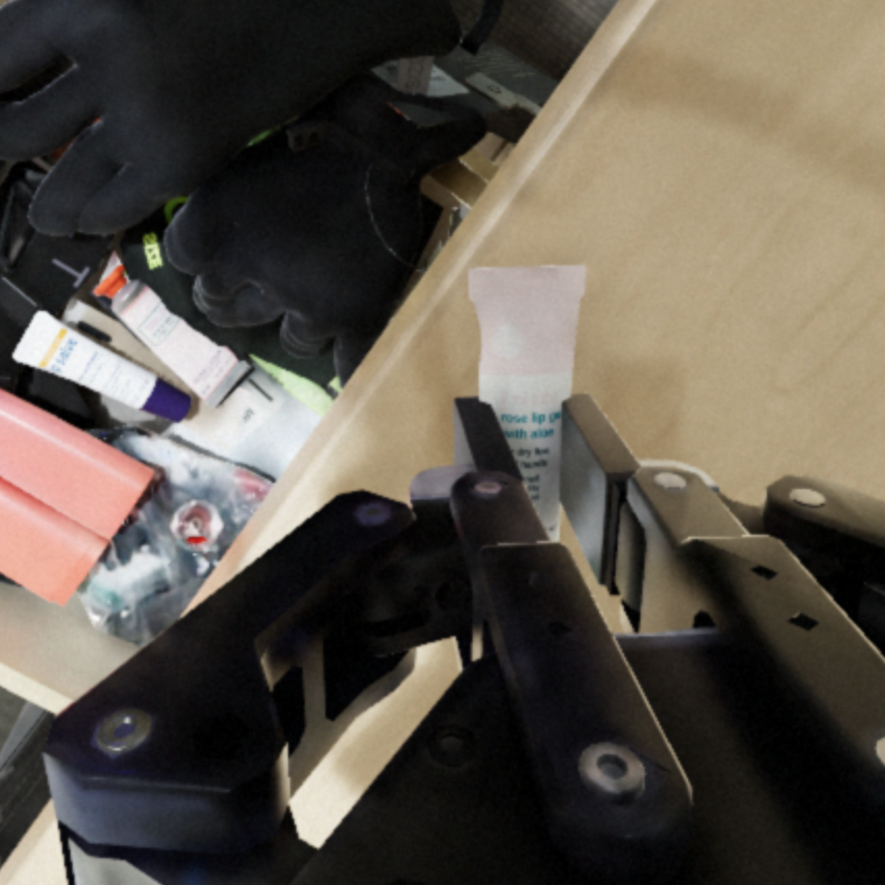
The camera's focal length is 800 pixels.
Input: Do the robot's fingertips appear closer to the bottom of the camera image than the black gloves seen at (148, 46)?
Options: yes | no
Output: yes
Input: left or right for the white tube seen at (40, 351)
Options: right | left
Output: left
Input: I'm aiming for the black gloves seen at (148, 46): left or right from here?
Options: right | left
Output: left
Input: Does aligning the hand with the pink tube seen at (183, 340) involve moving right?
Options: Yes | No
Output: No
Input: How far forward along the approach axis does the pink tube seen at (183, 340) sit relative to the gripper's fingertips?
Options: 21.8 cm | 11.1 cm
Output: 21.8 cm
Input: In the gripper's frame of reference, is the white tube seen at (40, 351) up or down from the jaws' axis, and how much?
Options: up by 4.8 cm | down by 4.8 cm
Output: down by 4.8 cm
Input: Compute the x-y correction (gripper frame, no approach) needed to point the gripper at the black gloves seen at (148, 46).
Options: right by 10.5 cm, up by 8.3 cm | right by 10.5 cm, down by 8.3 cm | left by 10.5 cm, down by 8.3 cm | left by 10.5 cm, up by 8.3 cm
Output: left by 10.5 cm, up by 8.3 cm
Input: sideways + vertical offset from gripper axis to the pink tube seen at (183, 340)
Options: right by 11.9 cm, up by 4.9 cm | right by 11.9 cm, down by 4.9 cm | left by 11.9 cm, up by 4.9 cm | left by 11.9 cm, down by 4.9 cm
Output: left by 11.9 cm, down by 4.9 cm
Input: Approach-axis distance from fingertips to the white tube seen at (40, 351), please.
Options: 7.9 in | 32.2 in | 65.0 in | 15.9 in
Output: 7.9 in
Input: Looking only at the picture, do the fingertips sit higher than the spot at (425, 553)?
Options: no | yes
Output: yes
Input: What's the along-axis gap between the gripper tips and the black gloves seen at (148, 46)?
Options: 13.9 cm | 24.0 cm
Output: 13.9 cm
